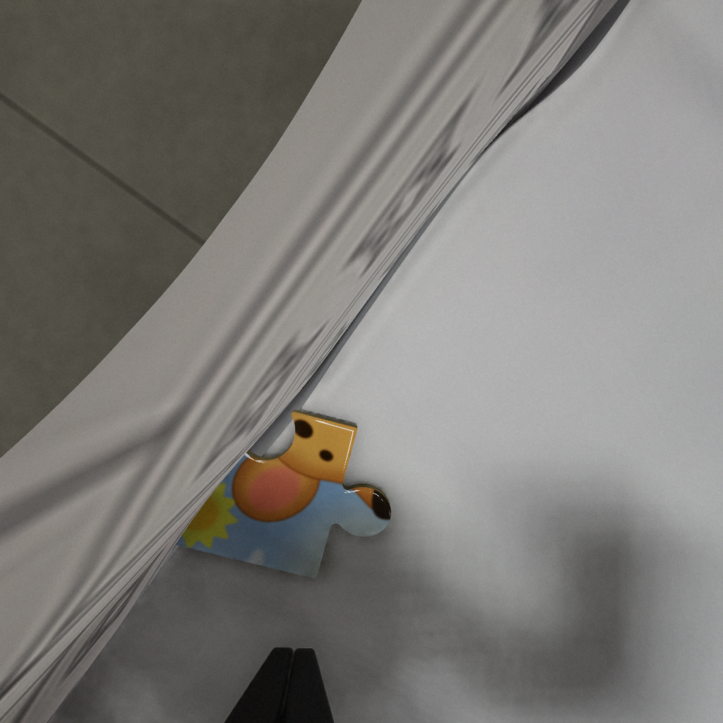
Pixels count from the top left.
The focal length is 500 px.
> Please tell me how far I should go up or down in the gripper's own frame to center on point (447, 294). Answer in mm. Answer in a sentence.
For the arm to point straight at point (447, 294), its up/down shift in the gripper's frame is 59 millimeters up.
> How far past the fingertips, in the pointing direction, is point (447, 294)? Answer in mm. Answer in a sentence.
The remaining forward travel before the fingers are even with point (447, 294) is 49 millimeters.
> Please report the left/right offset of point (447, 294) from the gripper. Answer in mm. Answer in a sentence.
With respect to the gripper tips, the lateral displacement of point (447, 294) is 33 millimeters to the right.
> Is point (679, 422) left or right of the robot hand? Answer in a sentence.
Measured against the claw, point (679, 422) lies right.
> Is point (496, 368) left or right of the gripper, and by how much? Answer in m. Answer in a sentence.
The lateral move that lines the hand up with point (496, 368) is 0.045 meters to the right.
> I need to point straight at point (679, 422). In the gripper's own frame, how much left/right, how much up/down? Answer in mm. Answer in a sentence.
To line the gripper up with point (679, 422) in its own frame, it should move 91 millimeters to the right and 30 millimeters up.
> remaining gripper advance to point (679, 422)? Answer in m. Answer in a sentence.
Ignoring sideways offset, point (679, 422) is ahead of the fingertips along the gripper's axis by 0.040 meters.
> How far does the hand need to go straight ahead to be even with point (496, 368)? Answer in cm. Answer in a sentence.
The forward offset of point (496, 368) from the gripper's fingertips along the gripper's pointing direction is 4.4 centimeters.
